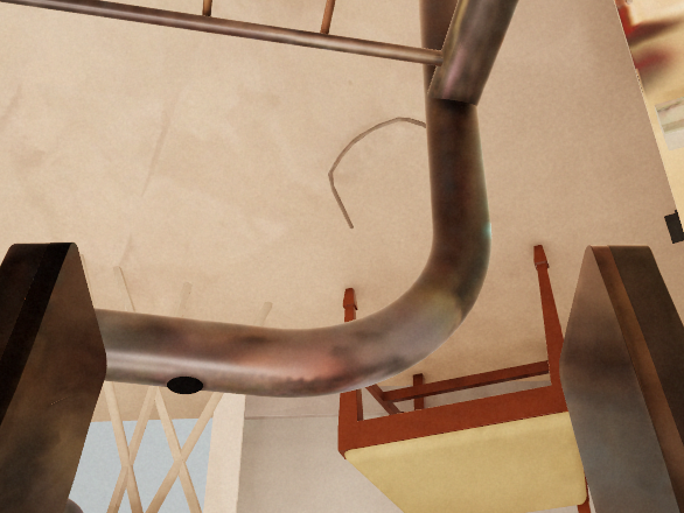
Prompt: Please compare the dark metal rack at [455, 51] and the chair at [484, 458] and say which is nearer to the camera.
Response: Looks like the dark metal rack.

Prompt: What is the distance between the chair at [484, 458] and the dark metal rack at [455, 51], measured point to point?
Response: Around 168 cm.

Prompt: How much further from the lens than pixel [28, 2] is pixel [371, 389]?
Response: About 183 cm further away.

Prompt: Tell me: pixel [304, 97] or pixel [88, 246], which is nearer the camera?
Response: Pixel [304, 97] is the nearer one.

